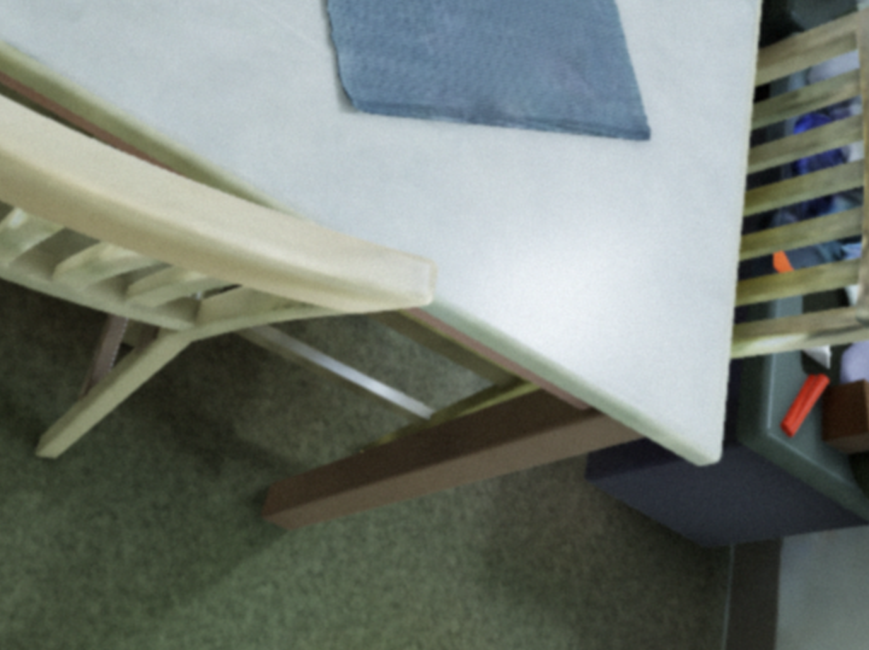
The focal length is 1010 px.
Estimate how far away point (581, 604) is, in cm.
164.5
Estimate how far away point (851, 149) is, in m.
1.570
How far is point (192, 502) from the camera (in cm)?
136.2
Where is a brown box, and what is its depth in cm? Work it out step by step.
Location: (851, 406)
Edge pixels: (850, 382), (859, 452)
Span in pixels = √((859 - 850)² + (452 - 382)²) = 71 px
Actual span ≈ 9.5 cm
Depth = focal length × actual span / span in pixels = 1010 × 9.5 / 71 = 135.1 cm
